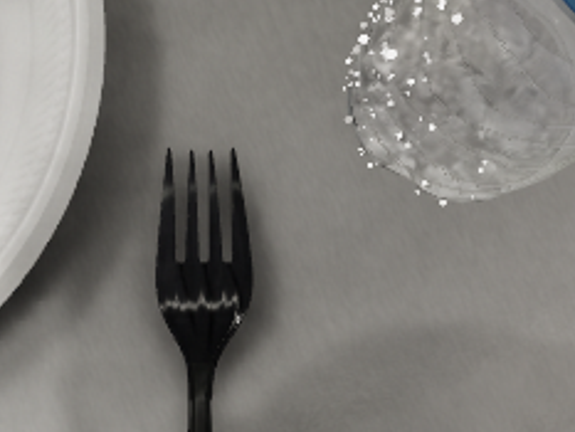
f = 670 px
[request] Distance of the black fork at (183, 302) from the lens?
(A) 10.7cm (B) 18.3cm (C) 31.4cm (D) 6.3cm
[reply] B
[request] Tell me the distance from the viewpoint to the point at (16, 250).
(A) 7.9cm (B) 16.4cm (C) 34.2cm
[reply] B
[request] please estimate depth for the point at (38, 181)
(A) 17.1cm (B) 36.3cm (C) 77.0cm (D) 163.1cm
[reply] A
